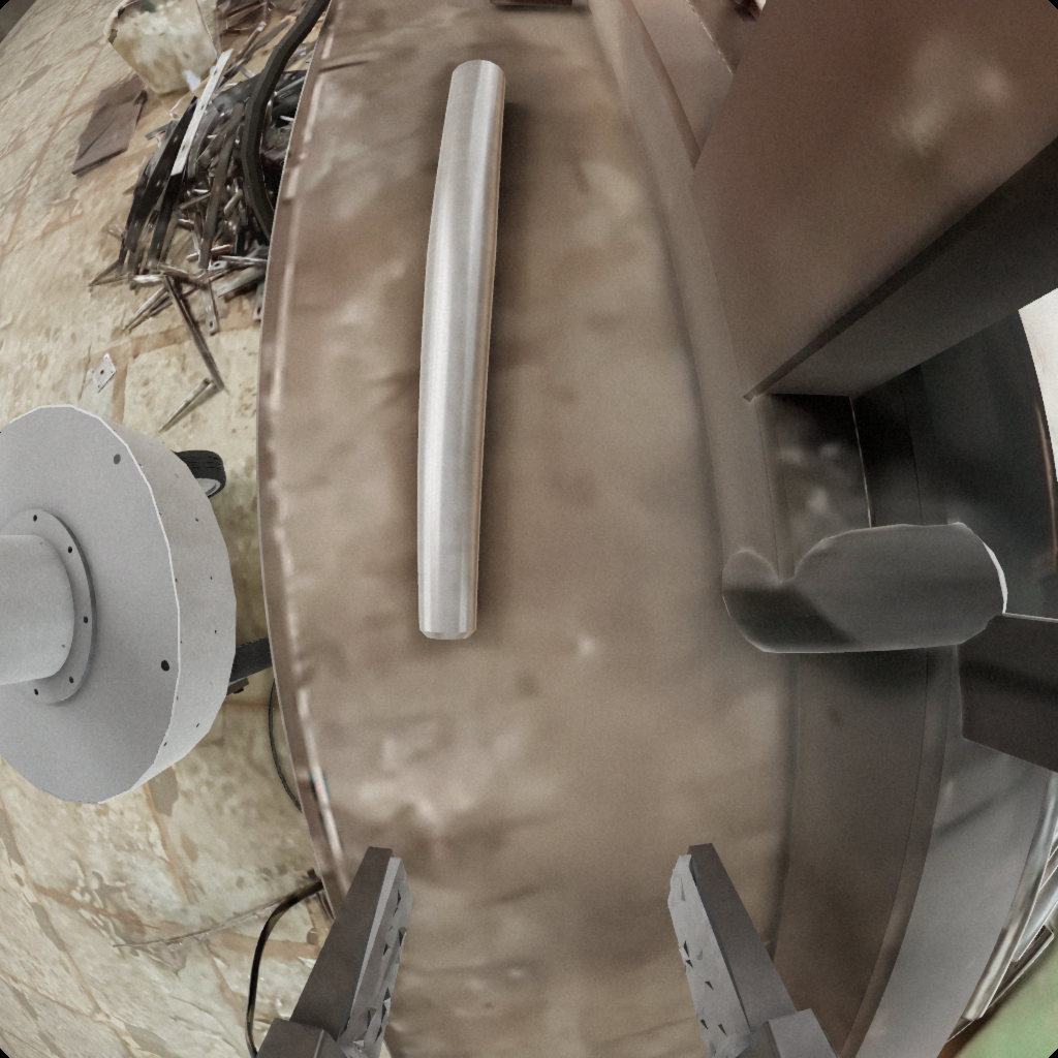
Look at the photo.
<question>Determine whether the silver metal rod located at 449,398 is wider than 3 centimeters. True or false?</question>
<answer>false</answer>
<question>Identify whichever of the silver metal rod located at 449,398 and the black grinder power cord located at 257,180 lies farther from the camera.</question>
<answer>the black grinder power cord</answer>
